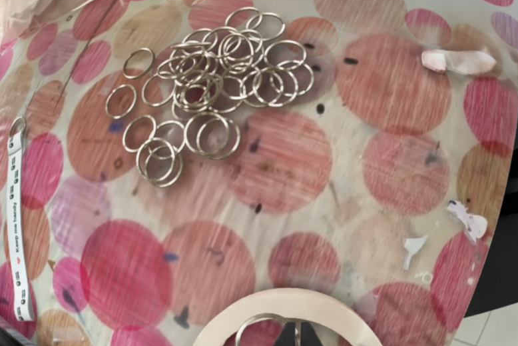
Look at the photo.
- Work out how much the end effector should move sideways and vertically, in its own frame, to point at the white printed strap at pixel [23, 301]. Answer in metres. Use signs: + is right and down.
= (-0.194, 0.037)
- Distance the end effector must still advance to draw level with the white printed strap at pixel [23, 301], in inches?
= 1.3
